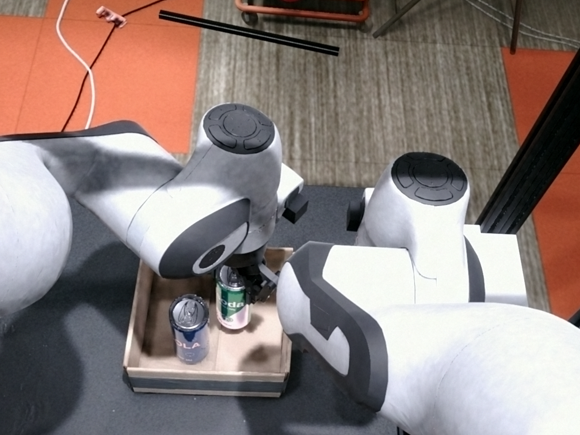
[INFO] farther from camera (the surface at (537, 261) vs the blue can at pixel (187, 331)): The surface at (537, 261)
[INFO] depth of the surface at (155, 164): 69cm
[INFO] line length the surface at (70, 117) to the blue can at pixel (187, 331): 136cm
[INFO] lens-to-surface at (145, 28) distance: 233cm
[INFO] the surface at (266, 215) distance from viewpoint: 77cm
